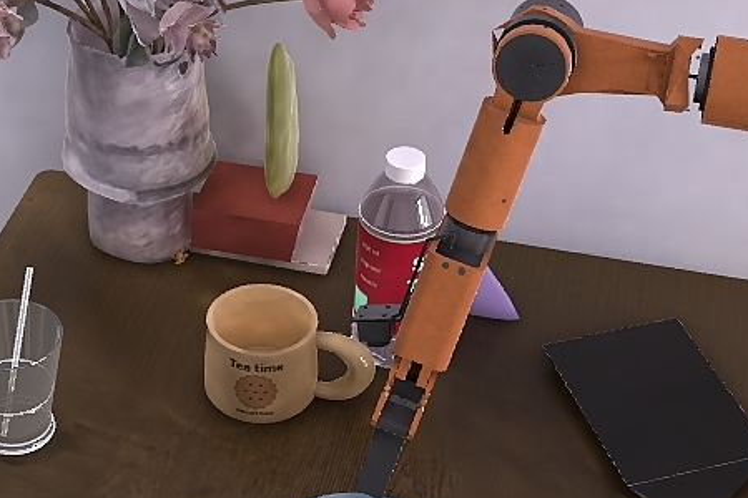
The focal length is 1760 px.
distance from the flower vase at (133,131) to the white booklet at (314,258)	0.2 m
